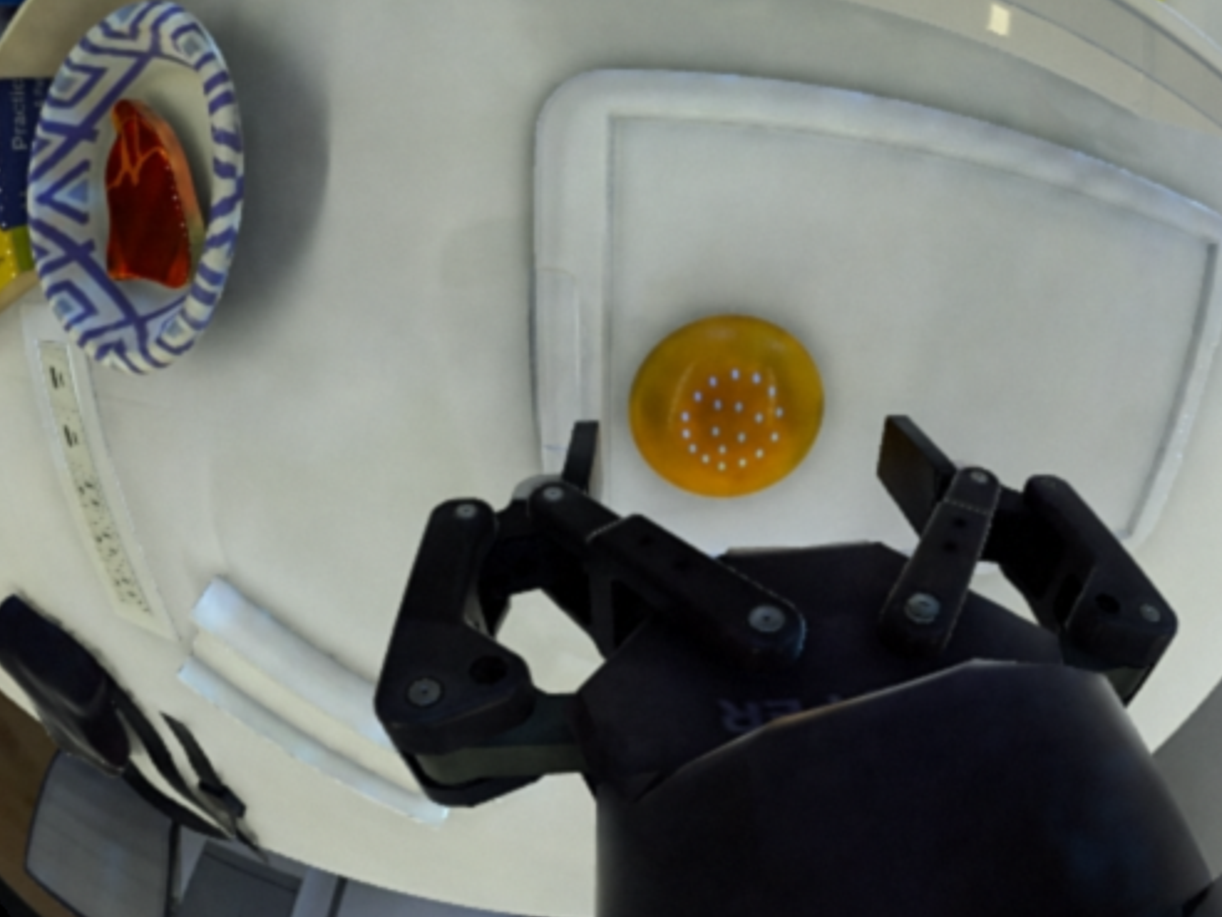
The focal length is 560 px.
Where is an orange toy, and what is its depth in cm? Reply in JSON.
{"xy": [731, 426], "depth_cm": 18.5}
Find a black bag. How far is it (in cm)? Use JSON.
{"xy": [93, 687], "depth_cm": 27.5}
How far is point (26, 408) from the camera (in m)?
0.198
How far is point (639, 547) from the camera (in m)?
0.094
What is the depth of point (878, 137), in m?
0.160
